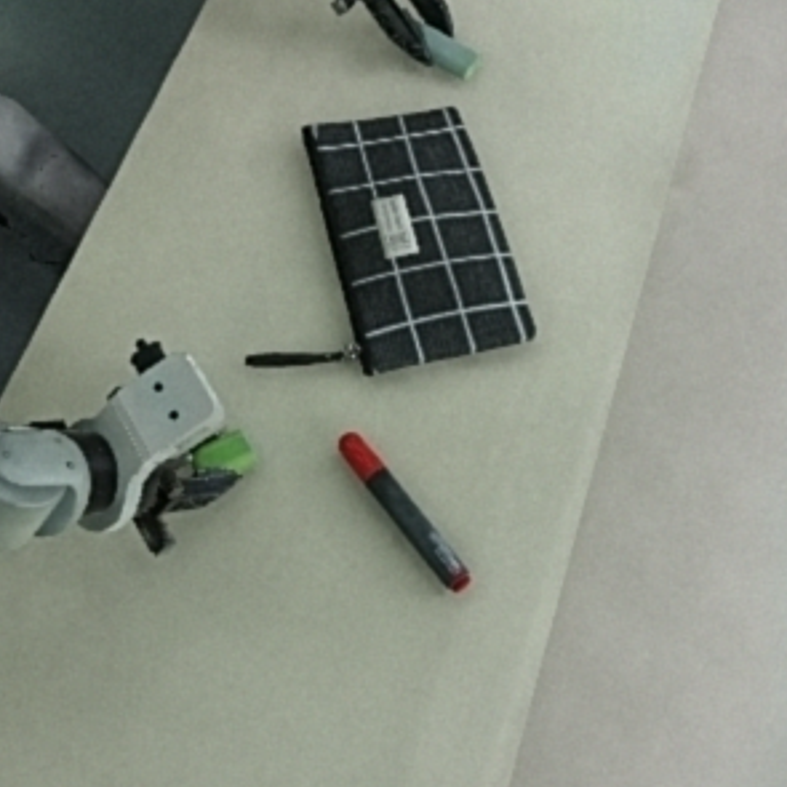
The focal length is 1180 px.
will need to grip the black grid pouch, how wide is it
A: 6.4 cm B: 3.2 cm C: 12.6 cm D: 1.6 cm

C: 12.6 cm

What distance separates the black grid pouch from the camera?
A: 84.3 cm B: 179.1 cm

A: 84.3 cm

